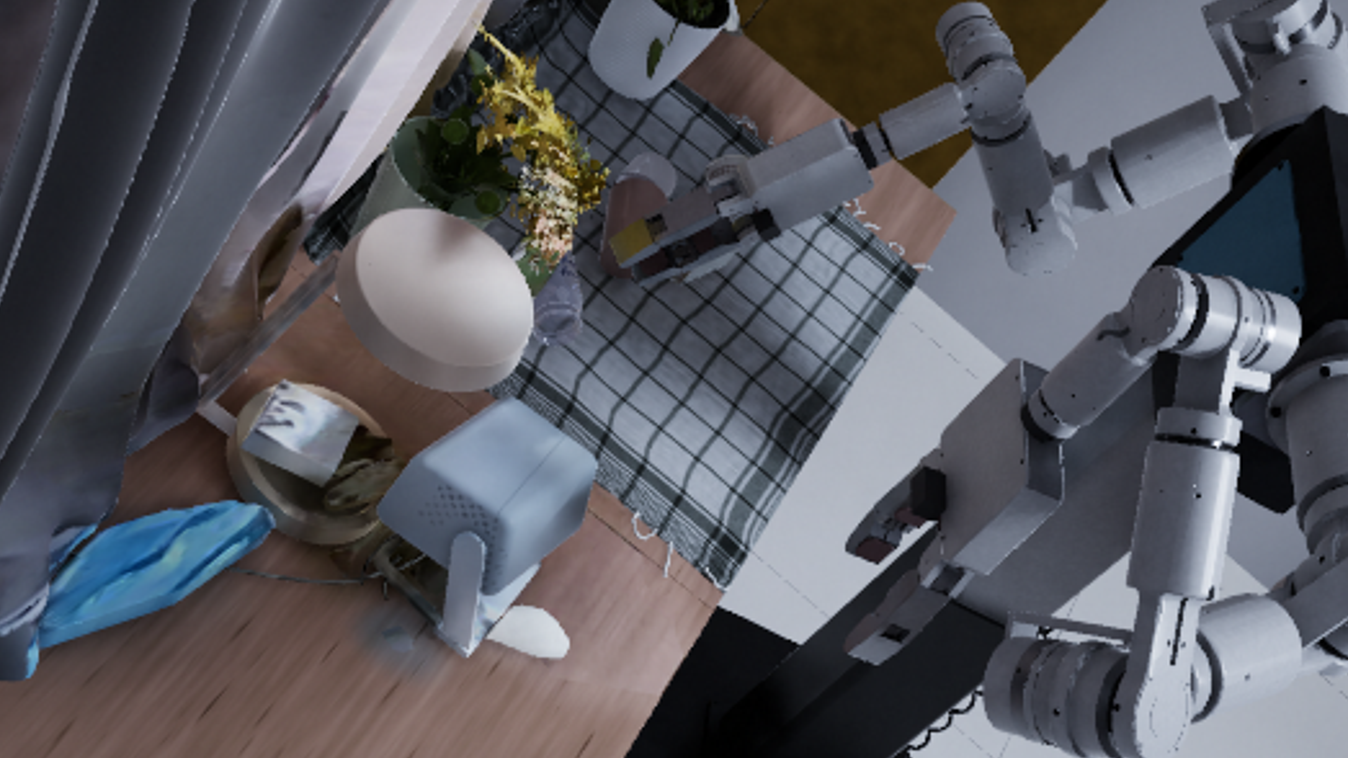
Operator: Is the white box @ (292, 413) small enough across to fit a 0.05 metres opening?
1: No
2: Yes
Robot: 1: No
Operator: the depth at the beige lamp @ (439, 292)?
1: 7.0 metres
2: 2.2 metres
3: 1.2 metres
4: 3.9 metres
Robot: 2: 2.2 metres
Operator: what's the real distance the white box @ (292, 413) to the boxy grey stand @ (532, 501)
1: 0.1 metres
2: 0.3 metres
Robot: 2: 0.3 metres
